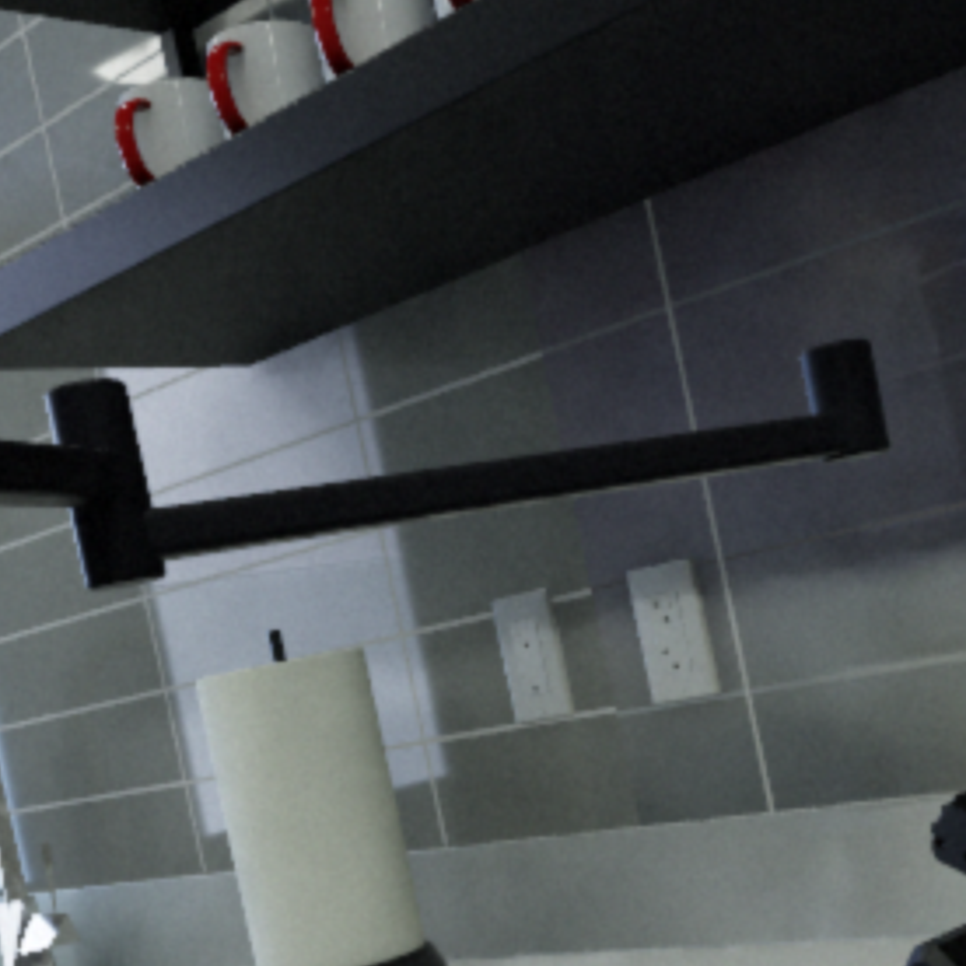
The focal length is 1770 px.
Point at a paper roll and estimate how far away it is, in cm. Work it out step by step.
Location: (281, 792)
Edges: (228, 835), (395, 799)
Apparent span = √((395 - 228)² + (835 - 799)²) = 171 px
Physical span ≈ 14.7 cm
Distance = focal length × physical span / apparent span = 1770 × 14.7 / 171 = 152.2 cm
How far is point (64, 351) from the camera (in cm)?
152.9
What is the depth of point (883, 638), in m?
1.336
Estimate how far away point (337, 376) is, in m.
1.675
